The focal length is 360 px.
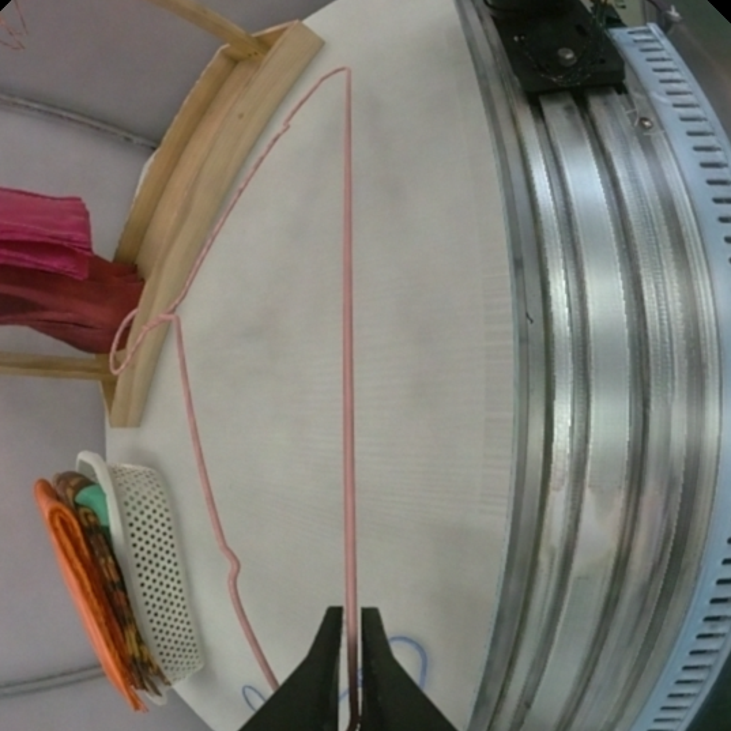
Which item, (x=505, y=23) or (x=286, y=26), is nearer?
(x=505, y=23)

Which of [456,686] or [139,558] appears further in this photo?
[139,558]

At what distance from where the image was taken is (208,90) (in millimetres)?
410

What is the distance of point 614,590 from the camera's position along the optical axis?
128 millimetres

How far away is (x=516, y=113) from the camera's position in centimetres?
17.3

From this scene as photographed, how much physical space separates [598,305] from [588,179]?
0.072 meters

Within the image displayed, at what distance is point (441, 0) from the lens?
20.8 centimetres

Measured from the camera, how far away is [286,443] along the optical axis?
25.7 centimetres

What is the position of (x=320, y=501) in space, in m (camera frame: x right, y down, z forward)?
(-0.031, 0.094, 0.234)

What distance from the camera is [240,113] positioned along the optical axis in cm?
29.6

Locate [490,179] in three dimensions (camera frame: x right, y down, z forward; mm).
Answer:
(73, -110, 183)

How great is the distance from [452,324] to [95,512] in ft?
1.265

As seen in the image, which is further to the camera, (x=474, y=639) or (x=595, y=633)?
(x=474, y=639)

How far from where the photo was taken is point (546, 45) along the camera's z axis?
0.138 meters

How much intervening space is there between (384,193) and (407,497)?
19.6cm

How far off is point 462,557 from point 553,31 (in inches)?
12.93

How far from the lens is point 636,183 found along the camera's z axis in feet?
0.437
